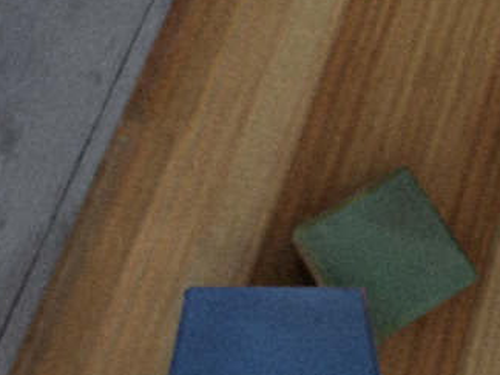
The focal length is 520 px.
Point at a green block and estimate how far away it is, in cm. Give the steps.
Location: (378, 230)
Edges: (346, 197), (421, 315)
Apparent size = √((421 - 346)² + (315 - 197)²) = 140 px
True size ≈ 2.9 cm
Distance from the camera = focal length · true size / apparent size = 520 · 2.9 / 140 = 10.8 cm
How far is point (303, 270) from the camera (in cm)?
14.0
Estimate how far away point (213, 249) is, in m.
0.141
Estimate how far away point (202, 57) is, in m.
0.153
